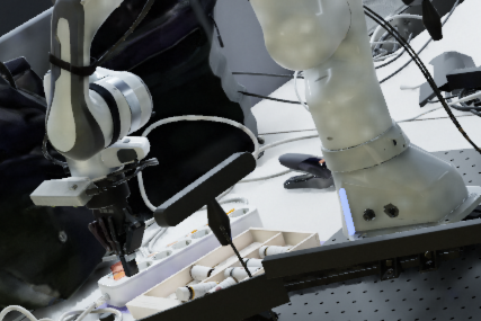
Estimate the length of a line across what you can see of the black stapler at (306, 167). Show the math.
Actual size ~ 6.1 cm
Edges: (306, 154), (306, 188)
Size in the image = 188 - 154 = 34 px
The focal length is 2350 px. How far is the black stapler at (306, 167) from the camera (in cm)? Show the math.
Depth = focal length * actual size / size in the image = 2350 * 6.1 / 34 = 421.6 cm
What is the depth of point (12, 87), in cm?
420.6
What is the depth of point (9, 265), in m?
4.087
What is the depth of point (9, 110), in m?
4.146
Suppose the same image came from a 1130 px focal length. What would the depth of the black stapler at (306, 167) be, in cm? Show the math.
Depth = focal length * actual size / size in the image = 1130 * 6.1 / 34 = 202.7 cm
